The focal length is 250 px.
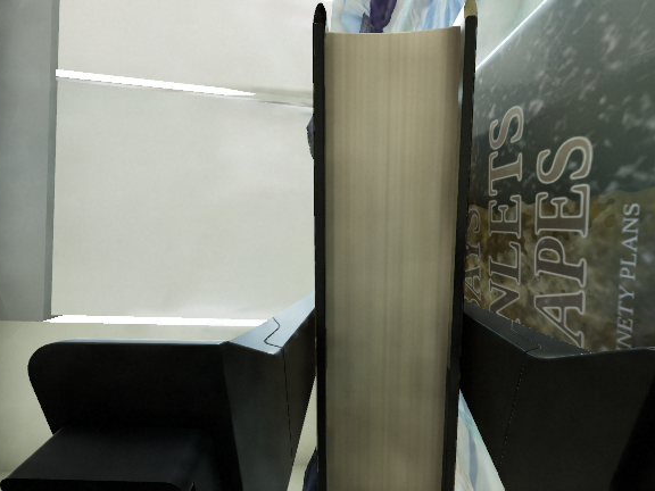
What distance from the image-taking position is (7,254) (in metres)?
1.36

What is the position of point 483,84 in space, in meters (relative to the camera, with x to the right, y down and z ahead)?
(0.082, -0.083, 0.123)

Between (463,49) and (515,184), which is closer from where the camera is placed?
(463,49)

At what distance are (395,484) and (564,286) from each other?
9.0cm

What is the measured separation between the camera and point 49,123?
1.35m

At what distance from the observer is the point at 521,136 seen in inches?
3.94

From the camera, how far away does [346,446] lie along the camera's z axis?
8.2cm

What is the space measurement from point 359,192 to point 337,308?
0.04 meters

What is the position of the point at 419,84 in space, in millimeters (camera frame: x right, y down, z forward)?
(27, -45, 69)

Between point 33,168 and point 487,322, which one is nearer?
point 487,322

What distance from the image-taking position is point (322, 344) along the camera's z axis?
0.253 ft

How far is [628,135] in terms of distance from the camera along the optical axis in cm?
6.3

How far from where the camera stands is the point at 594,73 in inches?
2.80

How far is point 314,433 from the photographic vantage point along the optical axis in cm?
140.7

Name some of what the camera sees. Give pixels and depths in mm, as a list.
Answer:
- book (421, 141): 70 mm

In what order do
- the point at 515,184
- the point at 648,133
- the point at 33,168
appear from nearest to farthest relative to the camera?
the point at 648,133
the point at 515,184
the point at 33,168

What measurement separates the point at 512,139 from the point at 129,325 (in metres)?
1.72
